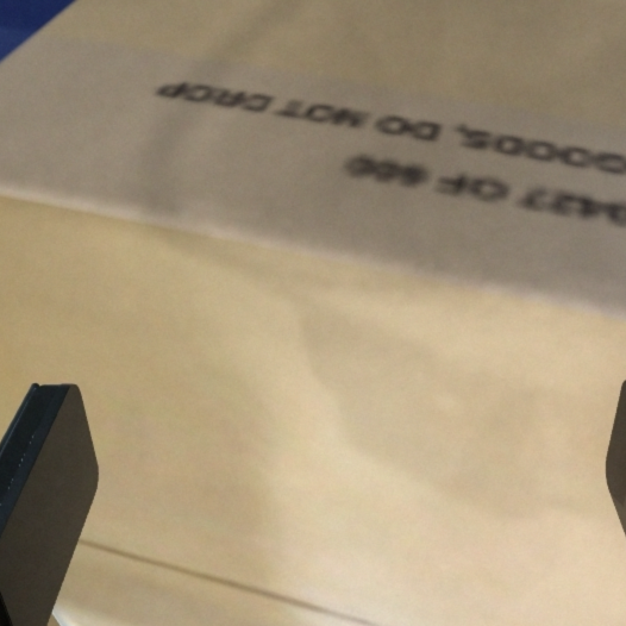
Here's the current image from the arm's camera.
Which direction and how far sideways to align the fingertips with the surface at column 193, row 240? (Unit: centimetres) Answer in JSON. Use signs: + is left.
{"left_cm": 4}
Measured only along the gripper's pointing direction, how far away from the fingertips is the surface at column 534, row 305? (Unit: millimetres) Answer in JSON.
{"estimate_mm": 25}
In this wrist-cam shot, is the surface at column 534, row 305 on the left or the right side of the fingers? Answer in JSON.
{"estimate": "right"}
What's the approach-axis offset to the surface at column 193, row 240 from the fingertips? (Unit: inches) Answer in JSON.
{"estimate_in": 2}
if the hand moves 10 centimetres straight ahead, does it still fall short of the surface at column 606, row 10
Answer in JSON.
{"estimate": true}
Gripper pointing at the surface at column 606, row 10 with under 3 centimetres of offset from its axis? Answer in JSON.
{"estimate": false}
